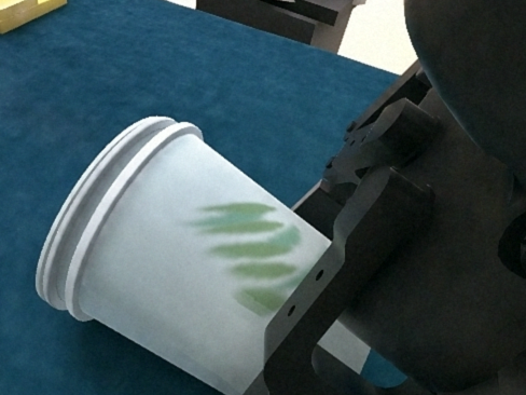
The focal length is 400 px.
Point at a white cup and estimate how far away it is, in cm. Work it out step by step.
Location: (187, 232)
Edges: (155, 332), (242, 172)
Span in the image = √((242 − 155)² + (332 − 172)²) = 182 px
True span ≈ 5.3 cm
Distance = focal length × true span ÷ span in the image = 400 × 5.3 ÷ 182 = 11.6 cm
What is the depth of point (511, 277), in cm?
4.6
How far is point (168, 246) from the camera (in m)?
0.110
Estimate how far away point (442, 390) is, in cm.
5.0
